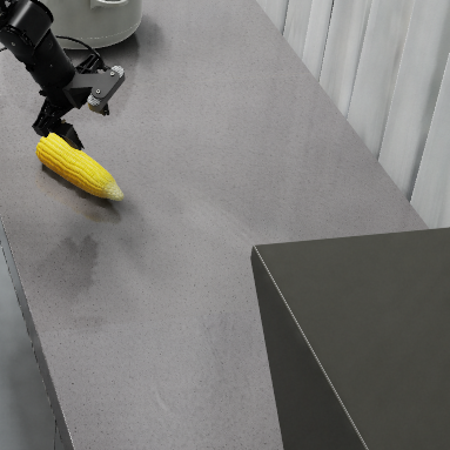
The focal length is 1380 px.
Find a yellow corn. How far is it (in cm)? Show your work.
Location: (86, 179)
Endpoints: (72, 183), (89, 157)
Span in pixels = √((89 − 72)² + (183 − 157)²) = 31 px
Actual span ≈ 4.7 cm
Depth = focal length × actual span ÷ span in pixels = 1380 × 4.7 ÷ 31 = 209.2 cm
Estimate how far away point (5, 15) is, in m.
1.862
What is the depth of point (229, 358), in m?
1.803
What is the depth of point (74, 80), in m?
1.944
